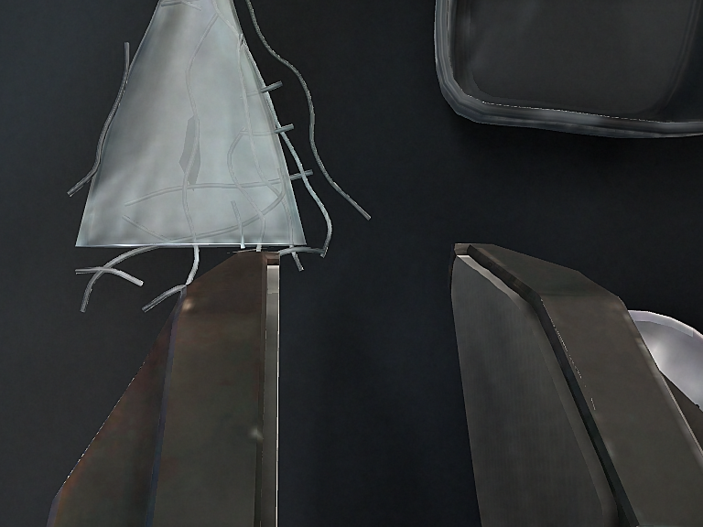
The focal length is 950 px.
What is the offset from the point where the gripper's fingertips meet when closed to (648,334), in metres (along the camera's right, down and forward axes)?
(0.040, 0.010, 0.027)

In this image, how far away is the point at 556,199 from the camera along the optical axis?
0.498 ft

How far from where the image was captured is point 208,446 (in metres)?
0.064

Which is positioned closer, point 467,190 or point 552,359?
point 552,359

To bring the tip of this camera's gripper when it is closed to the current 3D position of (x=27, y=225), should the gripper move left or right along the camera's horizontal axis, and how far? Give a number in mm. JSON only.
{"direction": "left", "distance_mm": 52}

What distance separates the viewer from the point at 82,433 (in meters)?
0.144

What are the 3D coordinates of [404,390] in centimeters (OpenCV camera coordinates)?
(0.8, 2.0, 14.8)

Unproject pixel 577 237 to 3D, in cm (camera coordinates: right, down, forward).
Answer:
(3.6, -0.4, 15.2)

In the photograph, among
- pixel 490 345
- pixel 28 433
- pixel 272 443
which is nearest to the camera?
pixel 272 443

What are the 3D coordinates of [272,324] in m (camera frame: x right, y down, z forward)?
(-0.007, 0.005, 0.079)

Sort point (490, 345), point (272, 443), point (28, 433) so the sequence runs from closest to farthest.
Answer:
point (272, 443)
point (490, 345)
point (28, 433)

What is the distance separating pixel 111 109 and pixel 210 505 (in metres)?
0.100

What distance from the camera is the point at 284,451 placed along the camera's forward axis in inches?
5.76

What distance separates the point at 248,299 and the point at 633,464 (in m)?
0.035

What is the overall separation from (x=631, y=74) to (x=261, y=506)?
0.113 meters

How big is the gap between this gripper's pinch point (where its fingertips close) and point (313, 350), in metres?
0.041

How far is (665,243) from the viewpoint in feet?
0.501

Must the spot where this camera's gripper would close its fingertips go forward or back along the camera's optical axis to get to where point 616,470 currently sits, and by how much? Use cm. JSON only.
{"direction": "back", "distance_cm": 4.8}

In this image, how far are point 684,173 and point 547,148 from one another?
2.2cm

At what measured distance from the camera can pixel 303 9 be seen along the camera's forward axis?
0.495 feet

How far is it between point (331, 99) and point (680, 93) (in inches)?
2.15

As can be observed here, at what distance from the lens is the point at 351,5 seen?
152 mm

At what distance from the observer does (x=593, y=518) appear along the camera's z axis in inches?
2.45

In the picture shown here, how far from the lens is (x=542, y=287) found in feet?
0.269

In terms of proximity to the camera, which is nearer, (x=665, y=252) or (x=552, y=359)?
(x=552, y=359)

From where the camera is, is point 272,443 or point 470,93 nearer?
point 272,443

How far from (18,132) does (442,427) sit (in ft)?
0.263
